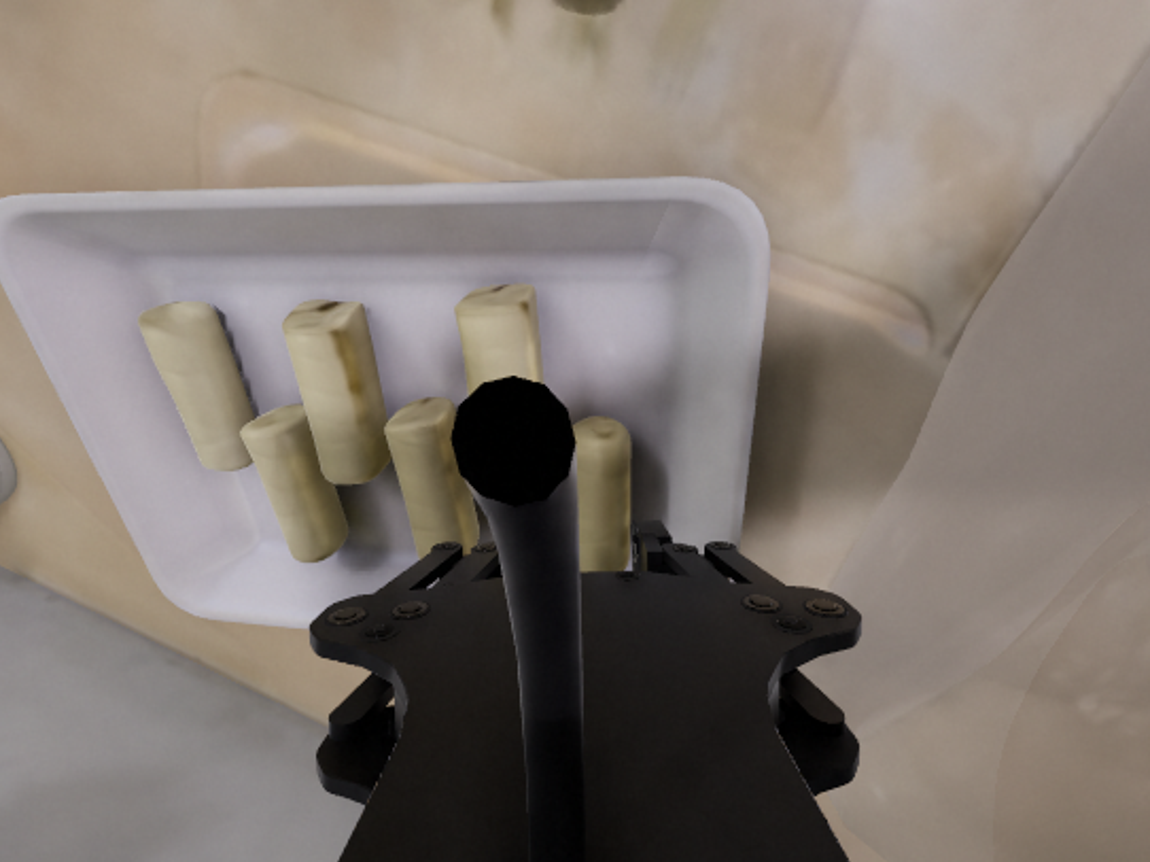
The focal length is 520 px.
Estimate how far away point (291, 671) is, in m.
0.296
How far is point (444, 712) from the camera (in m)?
0.062
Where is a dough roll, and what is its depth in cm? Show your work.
Pixel: (321, 521)
Edge pixels: (268, 412), (328, 556)
Size in the image = sqrt((328 - 268)^2 + (556 - 412)^2) = 156 px
Physical size ≈ 6.4 cm
Distance from the camera = focal length * physical size / size in the image = 520 * 6.4 / 156 = 21.3 cm
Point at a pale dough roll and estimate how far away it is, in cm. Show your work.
Pixel: (211, 412)
Edge pixels: (171, 303), (240, 469)
Size in the image = sqrt((240 - 171)^2 + (469 - 303)^2) = 180 px
Physical size ≈ 6.5 cm
Distance from the camera = focal length * physical size / size in the image = 520 * 6.5 / 180 = 18.8 cm
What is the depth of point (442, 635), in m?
0.080
